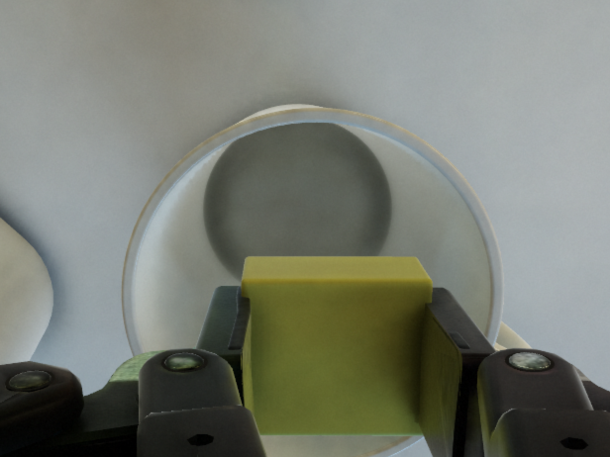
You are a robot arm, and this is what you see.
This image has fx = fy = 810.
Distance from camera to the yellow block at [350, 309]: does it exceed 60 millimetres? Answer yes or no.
yes
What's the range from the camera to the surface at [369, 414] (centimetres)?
14.1 centimetres
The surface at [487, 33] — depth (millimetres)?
269 millimetres
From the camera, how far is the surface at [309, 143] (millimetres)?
268 millimetres
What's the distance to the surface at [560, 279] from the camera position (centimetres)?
29.0 centimetres
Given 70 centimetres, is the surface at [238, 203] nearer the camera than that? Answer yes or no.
yes
